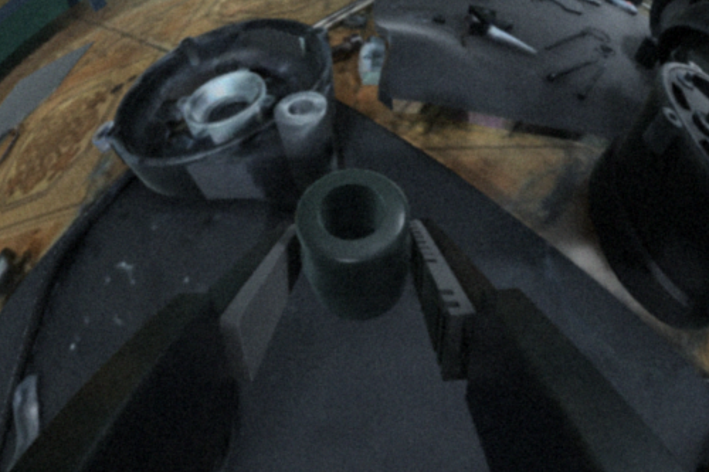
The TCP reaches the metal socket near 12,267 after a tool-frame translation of 0.24 meters left, 0.02 meters down and 0.04 meters forward.
